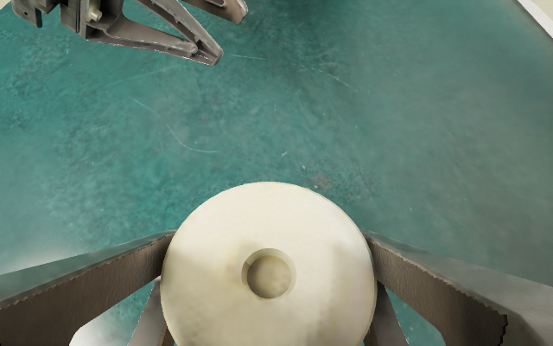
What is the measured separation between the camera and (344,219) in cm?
8.8

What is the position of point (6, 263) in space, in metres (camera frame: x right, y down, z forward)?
(-0.223, 0.075, 0.300)

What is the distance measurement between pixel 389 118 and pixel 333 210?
0.283 m

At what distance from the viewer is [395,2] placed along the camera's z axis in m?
0.405

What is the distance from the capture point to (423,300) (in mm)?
61

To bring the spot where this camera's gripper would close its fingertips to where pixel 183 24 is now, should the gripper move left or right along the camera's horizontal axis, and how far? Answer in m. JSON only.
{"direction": "left", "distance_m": 0.046}

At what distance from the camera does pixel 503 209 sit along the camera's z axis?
0.314 metres

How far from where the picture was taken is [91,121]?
1.148ft

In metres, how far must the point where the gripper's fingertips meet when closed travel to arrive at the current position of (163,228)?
0.220

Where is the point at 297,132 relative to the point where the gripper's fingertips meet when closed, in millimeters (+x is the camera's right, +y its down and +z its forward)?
(22, -61, 231)

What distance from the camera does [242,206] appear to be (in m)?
0.089

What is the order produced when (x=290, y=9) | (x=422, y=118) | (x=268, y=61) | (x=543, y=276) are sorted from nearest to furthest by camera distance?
(x=543, y=276)
(x=422, y=118)
(x=268, y=61)
(x=290, y=9)

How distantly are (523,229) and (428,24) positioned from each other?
22.9 centimetres

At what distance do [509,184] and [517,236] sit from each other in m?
0.047

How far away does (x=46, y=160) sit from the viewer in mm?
335

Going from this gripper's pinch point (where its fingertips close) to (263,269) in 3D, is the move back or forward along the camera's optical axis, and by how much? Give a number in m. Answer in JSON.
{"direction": "back", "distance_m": 0.027}

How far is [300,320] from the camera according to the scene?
78 millimetres

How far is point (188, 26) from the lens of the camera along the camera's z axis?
0.624 feet

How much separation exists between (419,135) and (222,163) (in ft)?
0.611

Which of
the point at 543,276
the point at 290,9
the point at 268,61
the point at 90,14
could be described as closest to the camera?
the point at 90,14

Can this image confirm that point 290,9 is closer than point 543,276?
No

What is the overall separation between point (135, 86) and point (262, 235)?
32.8cm

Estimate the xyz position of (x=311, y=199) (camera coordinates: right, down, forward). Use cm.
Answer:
(0.9, 0.7, 9.0)

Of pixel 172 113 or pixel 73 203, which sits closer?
pixel 73 203

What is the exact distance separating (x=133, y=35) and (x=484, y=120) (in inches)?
12.40

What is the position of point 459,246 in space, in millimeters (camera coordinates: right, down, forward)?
(152, 62, 303)

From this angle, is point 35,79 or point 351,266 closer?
point 351,266
